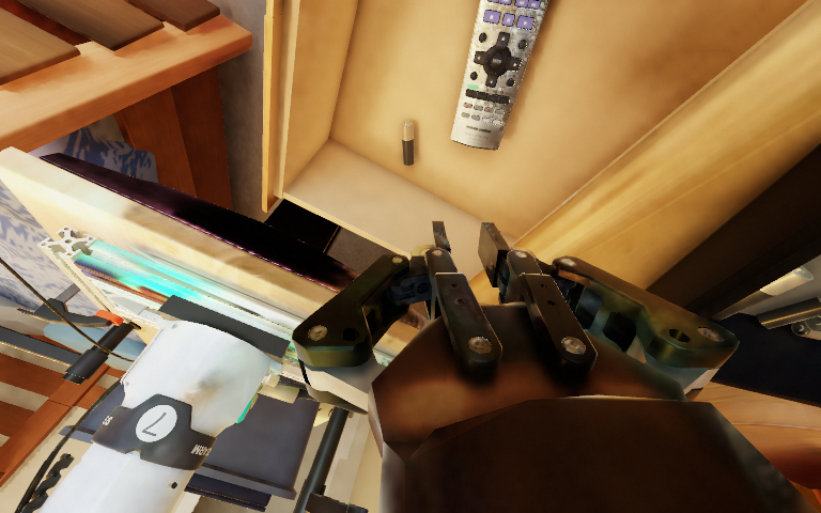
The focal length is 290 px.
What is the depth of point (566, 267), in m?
0.119
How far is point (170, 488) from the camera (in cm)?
31.6
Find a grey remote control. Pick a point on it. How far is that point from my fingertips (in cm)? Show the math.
Where the fingertips would meet: at (461, 237), depth ≈ 17.3 cm
Grey remote control: at (483, 104), depth ≈ 26.8 cm
Forward = object depth − fingertip depth = 26.8 − 17.3 = 9.5 cm
Right of the fingertips ≈ 3.8 cm
Down from the fingertips ≈ -13.2 cm
Distance = √(forward² + right² + down²) = √(9.5² + 3.8² + (-13.2)²) = 16.7 cm
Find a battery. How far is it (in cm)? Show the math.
Pixel: (409, 135)
Edges: (406, 120), (408, 165)
Size in the image = √((408 − 406)² + (165 − 120)²) = 45 px
Actual size ≈ 5.0 cm
Depth = focal length × actual size / size in the image = 290 × 5.0 / 45 = 32.2 cm
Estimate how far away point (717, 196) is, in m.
0.144
